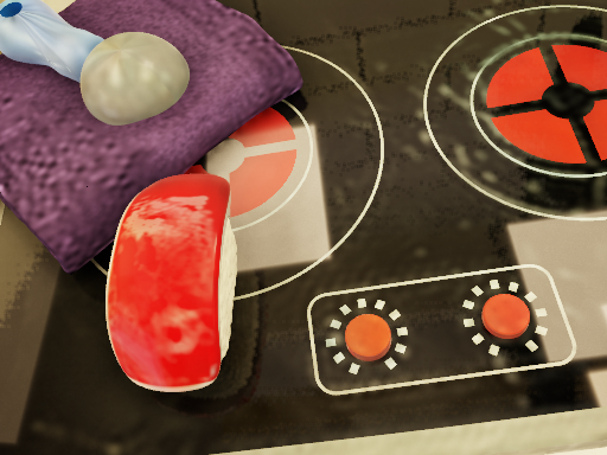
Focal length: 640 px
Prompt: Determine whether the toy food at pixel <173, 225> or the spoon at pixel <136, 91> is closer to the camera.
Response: toy food

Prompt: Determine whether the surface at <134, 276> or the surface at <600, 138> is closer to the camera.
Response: surface at <134, 276>

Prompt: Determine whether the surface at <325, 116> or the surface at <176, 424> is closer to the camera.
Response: surface at <176, 424>

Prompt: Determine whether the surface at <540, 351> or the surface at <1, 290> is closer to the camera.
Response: surface at <540, 351>

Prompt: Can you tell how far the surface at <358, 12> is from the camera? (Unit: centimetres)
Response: 24.4

